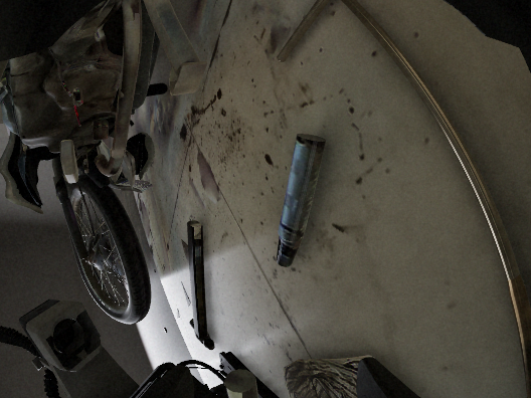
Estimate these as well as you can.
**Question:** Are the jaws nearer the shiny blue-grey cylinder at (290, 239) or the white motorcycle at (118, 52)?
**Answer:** The shiny blue-grey cylinder

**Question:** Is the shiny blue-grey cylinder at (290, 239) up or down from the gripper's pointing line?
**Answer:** Down

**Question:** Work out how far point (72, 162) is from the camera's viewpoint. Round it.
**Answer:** Approximately 36 cm

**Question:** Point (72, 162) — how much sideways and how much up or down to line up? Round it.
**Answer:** Left by 29 cm; up by 3 cm

